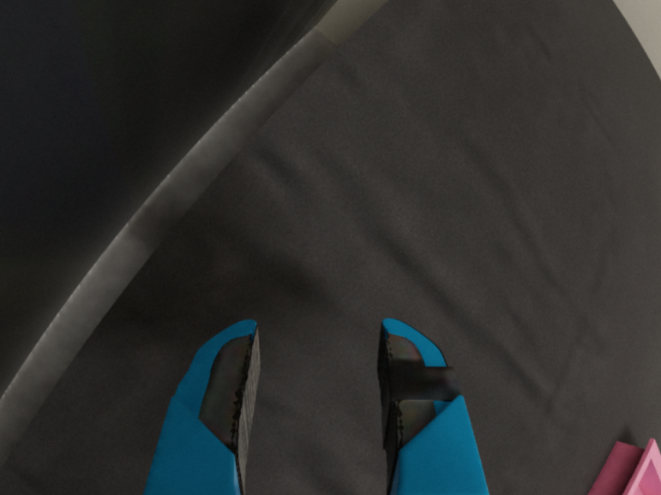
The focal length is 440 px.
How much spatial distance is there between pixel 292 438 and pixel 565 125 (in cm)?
46.4

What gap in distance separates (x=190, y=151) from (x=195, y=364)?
3.038ft

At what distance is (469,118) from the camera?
40.1cm

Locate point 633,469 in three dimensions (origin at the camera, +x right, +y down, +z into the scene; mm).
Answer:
(442, 311, 467)

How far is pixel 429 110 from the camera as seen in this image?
380 millimetres

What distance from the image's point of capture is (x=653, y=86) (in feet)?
2.04

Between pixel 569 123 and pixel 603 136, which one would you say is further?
pixel 603 136

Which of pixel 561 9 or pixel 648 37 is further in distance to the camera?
pixel 648 37

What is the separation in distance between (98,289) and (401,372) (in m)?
0.92

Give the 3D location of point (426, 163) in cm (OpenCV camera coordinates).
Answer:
(8.5, -7.5, 37.6)

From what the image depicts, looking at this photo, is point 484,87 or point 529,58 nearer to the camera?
point 484,87

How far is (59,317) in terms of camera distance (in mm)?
842

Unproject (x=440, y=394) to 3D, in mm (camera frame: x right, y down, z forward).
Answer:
(36, 47, 132)

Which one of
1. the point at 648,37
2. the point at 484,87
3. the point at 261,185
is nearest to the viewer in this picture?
the point at 261,185

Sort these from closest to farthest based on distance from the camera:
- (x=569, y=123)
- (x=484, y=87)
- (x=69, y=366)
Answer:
(x=69, y=366)
(x=484, y=87)
(x=569, y=123)

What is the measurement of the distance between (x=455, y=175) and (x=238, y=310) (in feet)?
0.75

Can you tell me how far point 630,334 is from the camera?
53.2 cm

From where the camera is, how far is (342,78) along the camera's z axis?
13.57 inches

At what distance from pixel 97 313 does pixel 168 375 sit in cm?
73.2

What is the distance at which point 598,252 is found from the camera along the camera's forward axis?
1.614 feet

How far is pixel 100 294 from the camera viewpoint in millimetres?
886

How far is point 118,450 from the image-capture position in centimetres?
26.0

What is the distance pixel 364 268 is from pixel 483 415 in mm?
205
